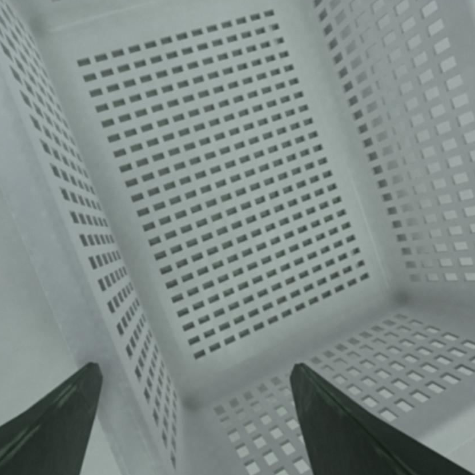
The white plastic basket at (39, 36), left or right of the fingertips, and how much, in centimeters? left by 10.5 cm
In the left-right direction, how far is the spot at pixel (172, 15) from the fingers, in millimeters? left by 17 mm
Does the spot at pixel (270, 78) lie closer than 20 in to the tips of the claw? yes
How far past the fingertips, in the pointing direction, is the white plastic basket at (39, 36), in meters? 0.209 m
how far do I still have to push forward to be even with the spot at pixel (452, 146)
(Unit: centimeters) 23.4 cm
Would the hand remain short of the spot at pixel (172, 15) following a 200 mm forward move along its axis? yes
